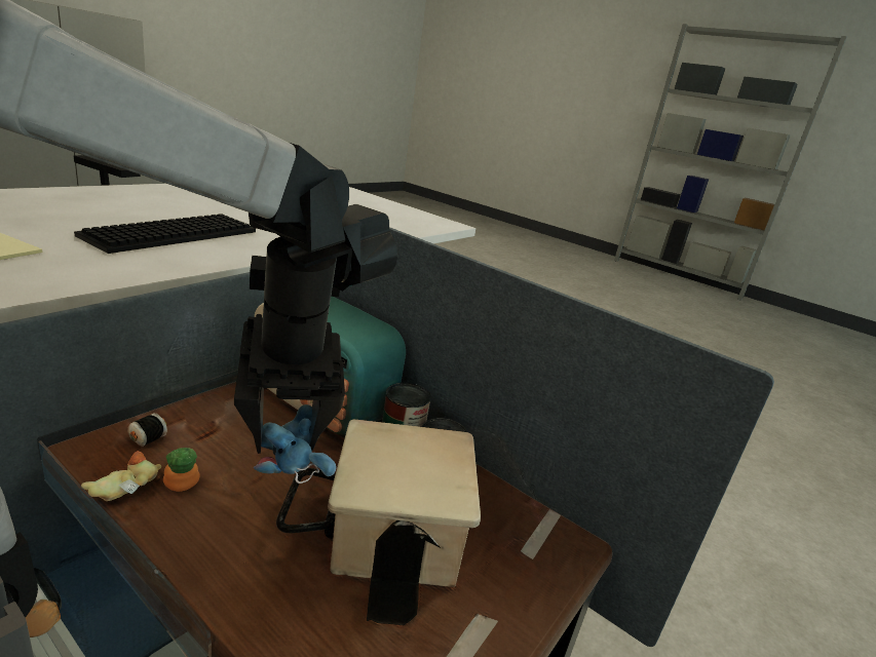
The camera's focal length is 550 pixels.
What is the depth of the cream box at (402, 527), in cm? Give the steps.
Real size ~ 20.6 cm
Edge pixels: (391, 623), (414, 426)
Size in pixels = sqrt((414 - 391)**2 + (623 - 426)**2) = 198 px
Distance = focal length * real size / size in pixels = 550 * 20.6 / 198 = 57.2 cm
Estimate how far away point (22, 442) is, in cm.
67.2
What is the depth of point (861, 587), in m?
1.593
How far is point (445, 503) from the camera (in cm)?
54.3
